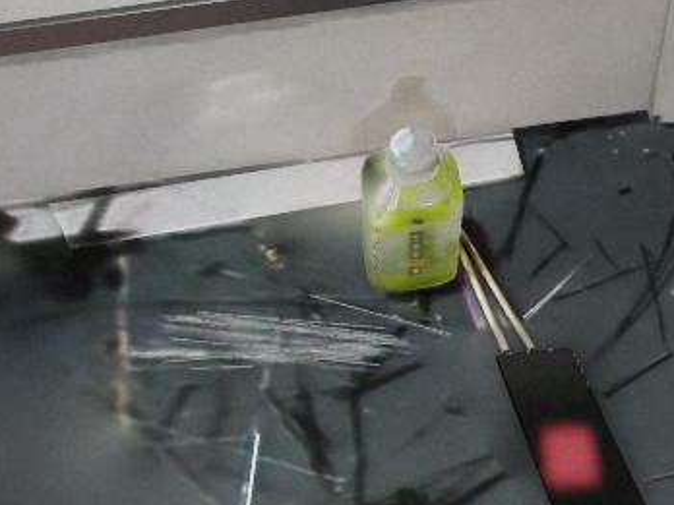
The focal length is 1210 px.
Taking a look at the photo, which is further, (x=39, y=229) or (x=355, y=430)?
(x=39, y=229)

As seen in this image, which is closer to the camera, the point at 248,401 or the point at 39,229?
the point at 248,401

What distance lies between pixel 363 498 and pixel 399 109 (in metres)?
0.401

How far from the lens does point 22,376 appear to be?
1215 mm

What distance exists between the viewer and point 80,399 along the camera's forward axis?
1.196m

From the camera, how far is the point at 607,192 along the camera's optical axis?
125.6cm

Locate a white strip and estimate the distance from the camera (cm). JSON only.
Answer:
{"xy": [117, 217], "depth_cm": 129.6}

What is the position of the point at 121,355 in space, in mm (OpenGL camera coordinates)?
(-212, -101, -1216)

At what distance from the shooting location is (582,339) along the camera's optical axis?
1.175 m

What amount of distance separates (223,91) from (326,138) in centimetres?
13.7

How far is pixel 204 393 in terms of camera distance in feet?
3.893

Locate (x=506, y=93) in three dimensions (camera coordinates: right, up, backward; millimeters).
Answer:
(177, 166, -1253)

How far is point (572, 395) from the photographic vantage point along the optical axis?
1139 mm

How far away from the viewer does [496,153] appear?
1.291m

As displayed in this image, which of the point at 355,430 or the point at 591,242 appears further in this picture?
the point at 591,242

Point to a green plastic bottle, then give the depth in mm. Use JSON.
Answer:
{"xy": [425, 215], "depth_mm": 1100}

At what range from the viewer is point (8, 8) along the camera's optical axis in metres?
1.074

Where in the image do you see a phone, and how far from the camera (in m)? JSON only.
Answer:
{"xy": [572, 451], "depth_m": 1.111}

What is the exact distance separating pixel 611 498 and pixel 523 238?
0.286 metres

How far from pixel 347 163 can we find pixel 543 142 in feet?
0.698
